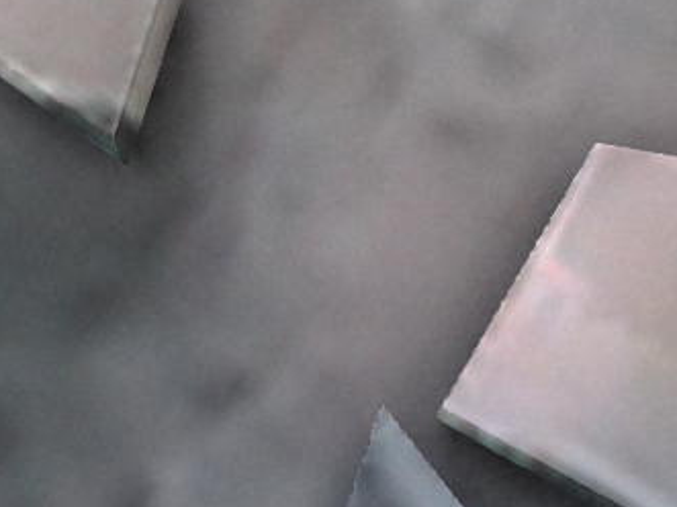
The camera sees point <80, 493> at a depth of 12 cm.
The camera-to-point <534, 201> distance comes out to 13 cm.
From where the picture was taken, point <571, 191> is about 12 cm away.
